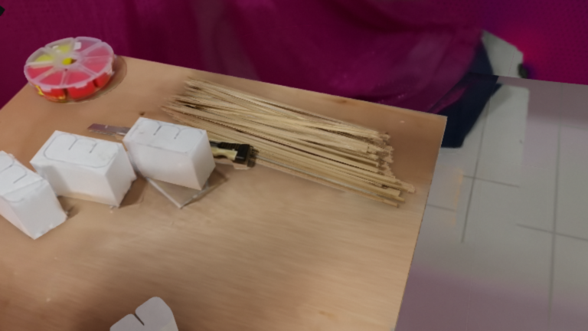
The direct distance between the spot at pixel (21, 221) and the utility knife near (235, 157) works out to 21.7 cm.
For the spot at pixel (21, 221) versus the round compartment box near (66, 66), closer to the camera is the spot at pixel (21, 221).
A straight line from the round compartment box near (66, 66) to the bamboo skewer near (272, 118) would be 27.1 cm long.
The camera sees the bamboo skewer near (272, 118) at a depth of 69.3 cm.
The extra depth of the spot at pixel (450, 108) over the spot at pixel (202, 137) is 111.1 cm.
From the look of it, the utility knife near (235, 157) is 64.7 cm from the camera.
The distance from the camera to the spot at pixel (27, 226) is 58.3 cm.
The spot at pixel (491, 78) and the spot at pixel (86, 56) differ in depth, and the closer of them is the spot at pixel (86, 56).
